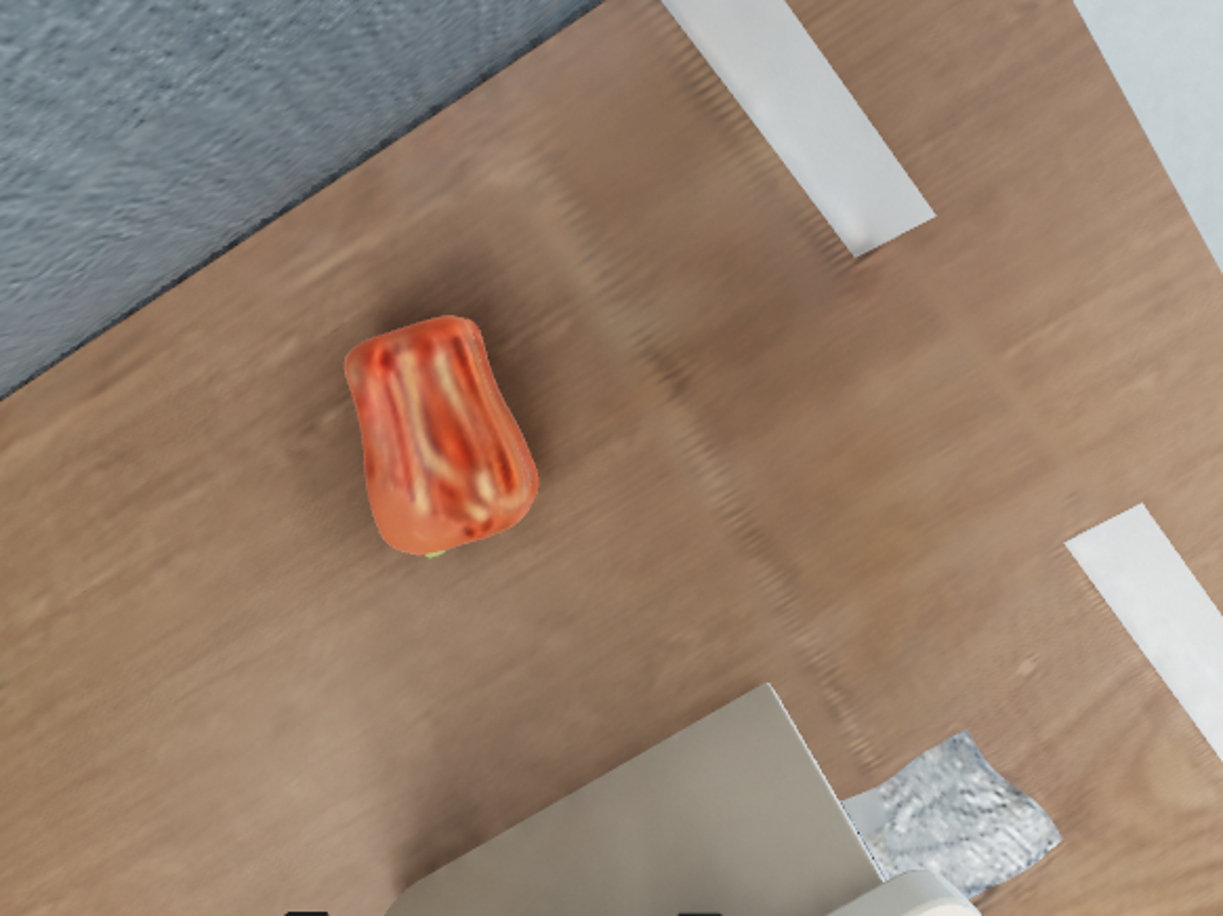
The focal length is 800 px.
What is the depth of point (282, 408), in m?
0.229
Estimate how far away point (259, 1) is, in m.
0.125
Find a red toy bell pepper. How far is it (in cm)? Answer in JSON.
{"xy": [467, 446], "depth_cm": 19.1}
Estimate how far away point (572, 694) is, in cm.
23.8
